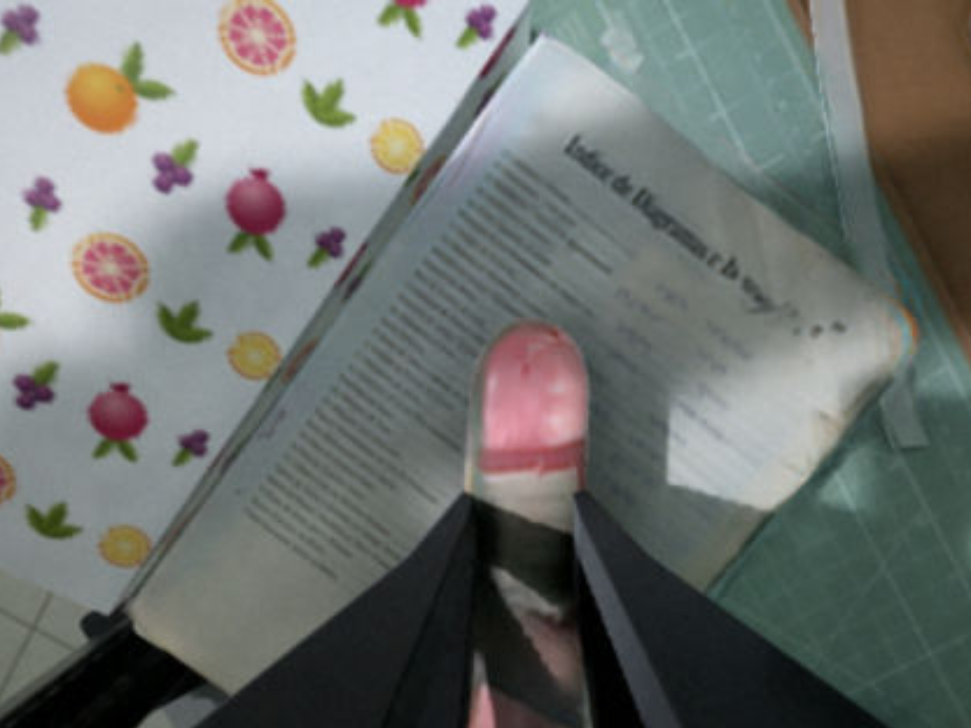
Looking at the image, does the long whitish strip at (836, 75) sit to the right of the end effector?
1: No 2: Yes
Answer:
2
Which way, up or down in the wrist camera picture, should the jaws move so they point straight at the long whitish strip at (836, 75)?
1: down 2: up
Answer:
2
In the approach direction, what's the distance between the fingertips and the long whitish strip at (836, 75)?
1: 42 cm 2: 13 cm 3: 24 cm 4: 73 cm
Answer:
2
